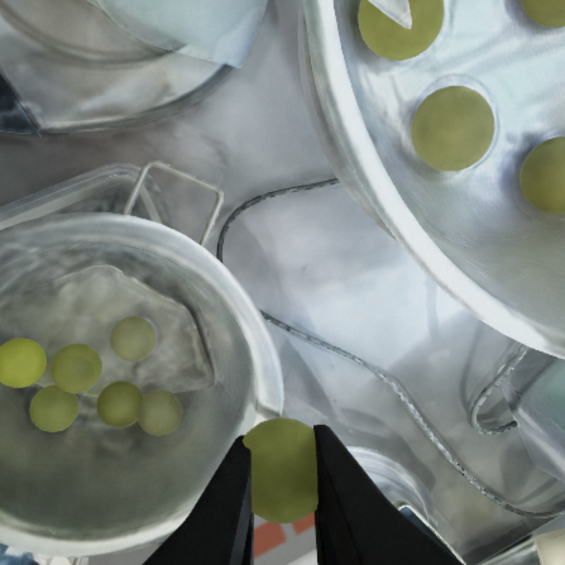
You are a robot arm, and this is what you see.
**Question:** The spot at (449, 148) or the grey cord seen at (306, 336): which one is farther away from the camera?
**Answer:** The grey cord seen at (306, 336)

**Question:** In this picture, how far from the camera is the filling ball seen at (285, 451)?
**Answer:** Around 3.9 inches

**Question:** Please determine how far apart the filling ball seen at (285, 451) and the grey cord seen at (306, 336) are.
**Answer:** Around 8.8 inches

